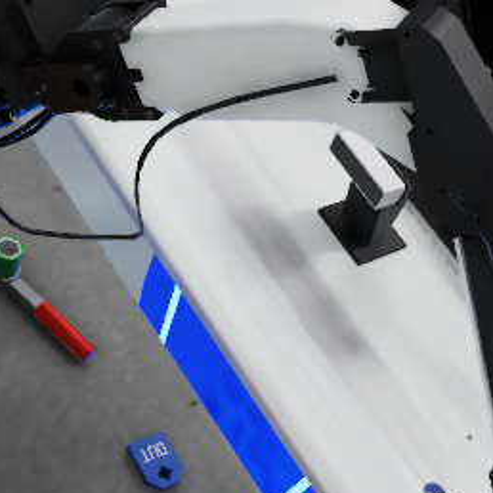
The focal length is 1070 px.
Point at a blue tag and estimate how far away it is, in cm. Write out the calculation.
Pixel: (148, 451)
Endpoints: (144, 439), (170, 487)
Size in pixels = sqrt((170 - 144)^2 + (487 - 439)^2) = 55 px
True size ≈ 4.0 cm
Distance from the camera = focal length * true size / size in pixels = 1070 * 4.0 / 55 = 77.8 cm
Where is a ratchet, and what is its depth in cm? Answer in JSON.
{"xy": [69, 329], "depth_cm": 79.5}
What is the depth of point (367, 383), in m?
0.875
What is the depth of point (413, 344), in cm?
91.4
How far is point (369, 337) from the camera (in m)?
0.903
